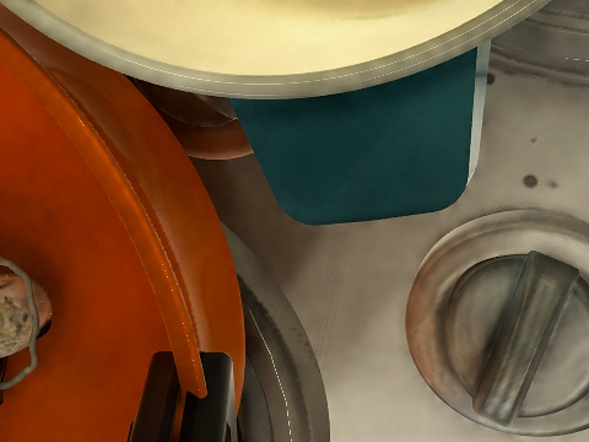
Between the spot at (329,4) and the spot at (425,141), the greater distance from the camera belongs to the spot at (329,4).
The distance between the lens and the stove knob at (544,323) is 183 millimeters.
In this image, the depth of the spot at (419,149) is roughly 119 millimeters.
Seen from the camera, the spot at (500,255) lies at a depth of 193 millimeters.
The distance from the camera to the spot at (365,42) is 132 millimeters.
